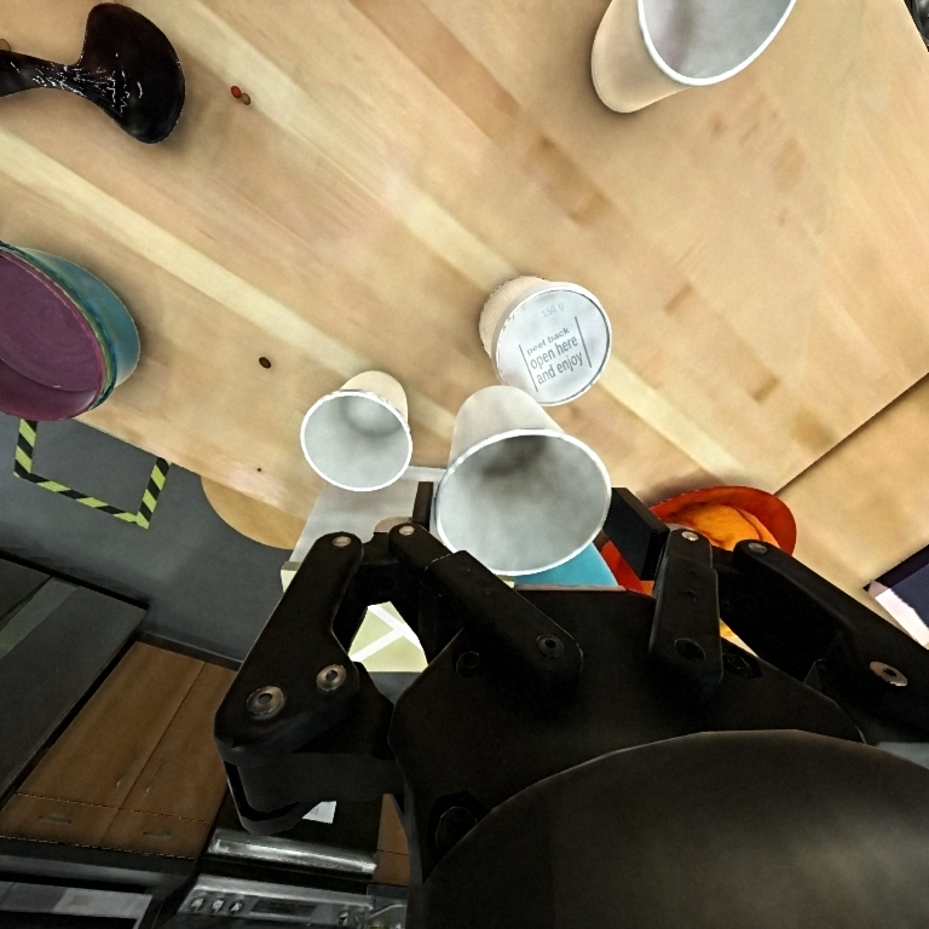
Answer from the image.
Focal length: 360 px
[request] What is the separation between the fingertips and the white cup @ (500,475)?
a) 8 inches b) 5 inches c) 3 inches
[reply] c) 3 inches
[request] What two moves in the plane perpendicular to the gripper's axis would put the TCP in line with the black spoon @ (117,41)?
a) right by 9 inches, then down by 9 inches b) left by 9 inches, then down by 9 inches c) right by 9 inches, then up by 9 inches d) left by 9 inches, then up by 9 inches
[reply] d) left by 9 inches, then up by 9 inches
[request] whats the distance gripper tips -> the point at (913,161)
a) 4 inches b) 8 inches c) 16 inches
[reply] c) 16 inches
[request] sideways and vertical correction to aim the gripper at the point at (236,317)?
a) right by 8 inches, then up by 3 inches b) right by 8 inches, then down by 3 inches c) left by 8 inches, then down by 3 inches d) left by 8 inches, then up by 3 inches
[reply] d) left by 8 inches, then up by 3 inches
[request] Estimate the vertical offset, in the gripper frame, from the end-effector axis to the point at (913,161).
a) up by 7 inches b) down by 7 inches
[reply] a) up by 7 inches
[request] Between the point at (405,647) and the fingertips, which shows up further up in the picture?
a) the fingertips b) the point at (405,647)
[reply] a) the fingertips
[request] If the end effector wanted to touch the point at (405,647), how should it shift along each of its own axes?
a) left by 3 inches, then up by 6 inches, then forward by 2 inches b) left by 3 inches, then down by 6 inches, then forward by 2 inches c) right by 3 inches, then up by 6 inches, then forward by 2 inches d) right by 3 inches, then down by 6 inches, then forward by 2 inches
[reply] b) left by 3 inches, then down by 6 inches, then forward by 2 inches
